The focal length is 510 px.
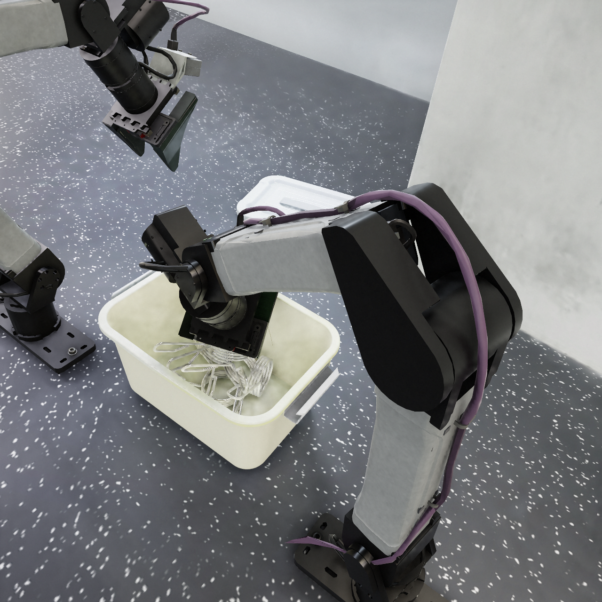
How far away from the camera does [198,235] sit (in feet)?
1.81

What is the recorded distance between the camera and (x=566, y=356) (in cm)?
87.8

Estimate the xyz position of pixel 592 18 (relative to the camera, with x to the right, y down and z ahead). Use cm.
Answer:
(37.0, -36.0, 64.7)

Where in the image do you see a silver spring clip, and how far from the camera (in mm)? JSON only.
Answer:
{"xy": [233, 376], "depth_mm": 732}

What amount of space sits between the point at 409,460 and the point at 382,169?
1.07m

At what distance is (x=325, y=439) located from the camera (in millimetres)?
713

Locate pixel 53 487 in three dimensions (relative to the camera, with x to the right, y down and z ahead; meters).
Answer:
(-0.304, 0.230, 0.626)

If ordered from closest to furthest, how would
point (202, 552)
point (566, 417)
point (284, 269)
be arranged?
1. point (284, 269)
2. point (202, 552)
3. point (566, 417)

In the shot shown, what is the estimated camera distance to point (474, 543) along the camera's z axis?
0.62 meters

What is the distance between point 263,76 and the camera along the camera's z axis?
5.756 ft

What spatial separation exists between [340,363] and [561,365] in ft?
1.25

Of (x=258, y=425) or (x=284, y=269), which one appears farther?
(x=258, y=425)

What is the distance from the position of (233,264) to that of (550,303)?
63.8cm

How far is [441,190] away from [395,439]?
181 millimetres

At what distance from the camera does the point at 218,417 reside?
23.26 inches

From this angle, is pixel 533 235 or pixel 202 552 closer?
pixel 202 552

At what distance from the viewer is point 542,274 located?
84.8cm

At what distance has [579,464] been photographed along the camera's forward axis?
2.364 feet
